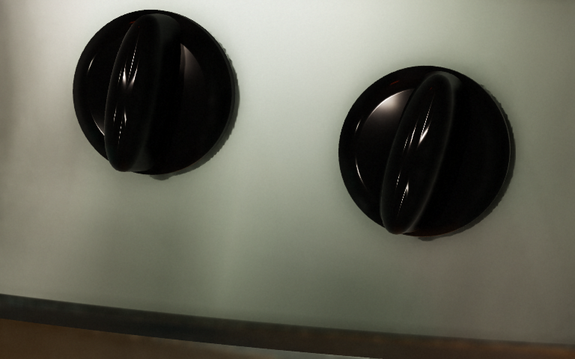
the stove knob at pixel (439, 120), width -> 4.6 centimeters
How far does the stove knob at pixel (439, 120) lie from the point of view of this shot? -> 39.0 centimeters
